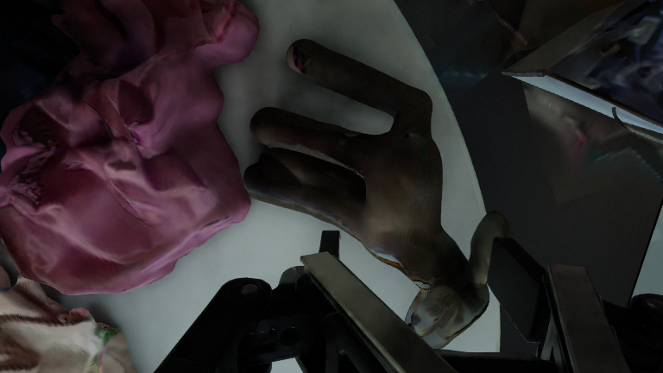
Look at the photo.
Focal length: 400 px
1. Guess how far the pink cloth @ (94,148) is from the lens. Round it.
24 centimetres
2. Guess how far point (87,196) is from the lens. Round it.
25 centimetres
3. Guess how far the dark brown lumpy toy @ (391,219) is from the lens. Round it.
22 centimetres
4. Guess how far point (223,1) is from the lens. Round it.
24 centimetres
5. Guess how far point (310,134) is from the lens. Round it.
23 centimetres
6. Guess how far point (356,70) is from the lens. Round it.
24 centimetres
